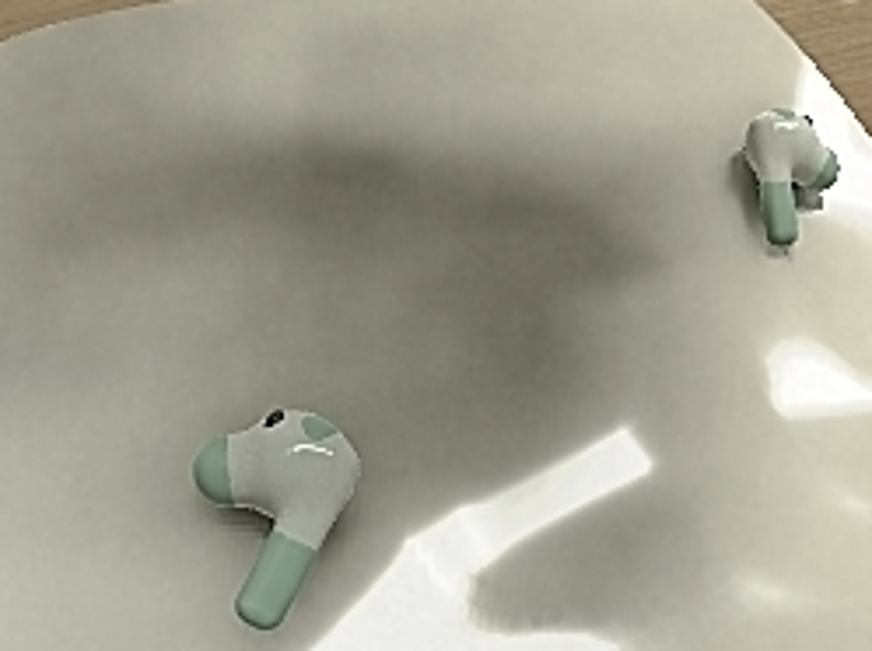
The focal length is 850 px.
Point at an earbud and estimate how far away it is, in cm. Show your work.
Pixel: (320, 463)
Endpoints: (193, 471), (321, 541)
Apparent span = √((321 - 193)² + (541 - 471)²) = 146 px
True span ≈ 2.1 cm
Depth = focal length × true span / apparent span = 850 × 2.1 / 146 = 12.2 cm
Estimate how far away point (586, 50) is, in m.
0.184
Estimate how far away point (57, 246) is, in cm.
13.9
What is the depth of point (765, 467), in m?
0.142
